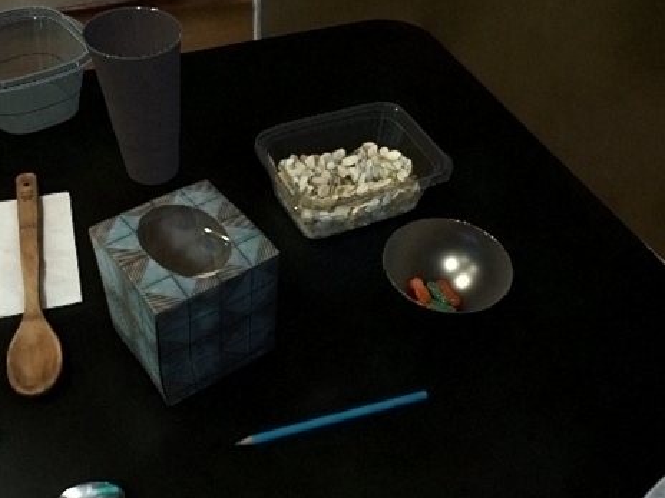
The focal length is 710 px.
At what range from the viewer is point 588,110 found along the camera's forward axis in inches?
33.25

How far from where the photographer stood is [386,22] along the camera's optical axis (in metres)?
1.112

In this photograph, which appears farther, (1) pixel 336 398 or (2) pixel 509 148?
(2) pixel 509 148

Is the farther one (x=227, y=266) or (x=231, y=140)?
(x=231, y=140)

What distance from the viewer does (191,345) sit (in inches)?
22.70

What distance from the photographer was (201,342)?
0.582 metres

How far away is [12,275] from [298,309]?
11.31 inches

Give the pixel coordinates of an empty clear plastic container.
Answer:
(35, 45)

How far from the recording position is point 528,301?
730 millimetres

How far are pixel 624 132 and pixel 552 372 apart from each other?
301 millimetres

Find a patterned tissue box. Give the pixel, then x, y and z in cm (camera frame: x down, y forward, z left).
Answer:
(175, 332), at (6.5, 55.0, 12.2)

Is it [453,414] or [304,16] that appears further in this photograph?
[304,16]

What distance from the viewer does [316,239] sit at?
771 millimetres

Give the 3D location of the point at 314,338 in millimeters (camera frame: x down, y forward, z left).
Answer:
(86, 677, 17)

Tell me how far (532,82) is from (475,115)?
0.266ft

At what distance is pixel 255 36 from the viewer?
1.850 m

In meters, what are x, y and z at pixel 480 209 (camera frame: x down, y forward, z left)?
(-0.044, 0.824, -0.170)

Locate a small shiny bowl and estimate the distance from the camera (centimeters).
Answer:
[437, 252], 73.7 centimeters

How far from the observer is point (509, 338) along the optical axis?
69.4 centimetres

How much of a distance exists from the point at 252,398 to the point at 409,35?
674 millimetres

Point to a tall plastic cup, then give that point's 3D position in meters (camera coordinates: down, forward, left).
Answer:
[151,69], at (-0.172, 0.696, 0.175)
